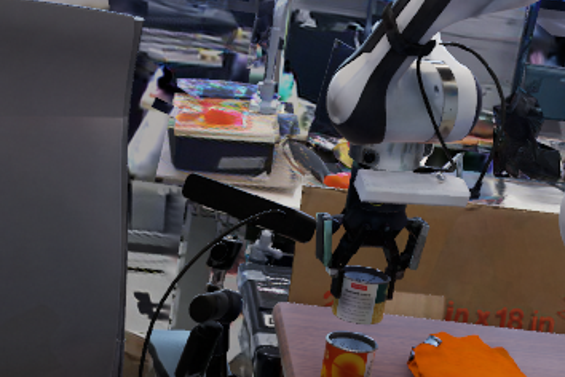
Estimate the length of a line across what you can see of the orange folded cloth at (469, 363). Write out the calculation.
Actual size ≈ 14.6 cm
Opposite edges: (408, 359), (518, 367)
Apparent size = √((518 − 408)² + (367 − 359)²) = 110 px
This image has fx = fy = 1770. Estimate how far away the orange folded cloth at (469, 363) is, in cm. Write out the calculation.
Depth = focal length × actual size / apparent size = 1770 × 14.6 / 110 = 234.9 cm
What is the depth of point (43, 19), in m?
2.342
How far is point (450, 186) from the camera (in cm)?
208.7
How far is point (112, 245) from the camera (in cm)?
234.0
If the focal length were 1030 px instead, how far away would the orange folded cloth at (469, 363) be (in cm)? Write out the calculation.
Depth = focal length × actual size / apparent size = 1030 × 14.6 / 110 = 136.7 cm
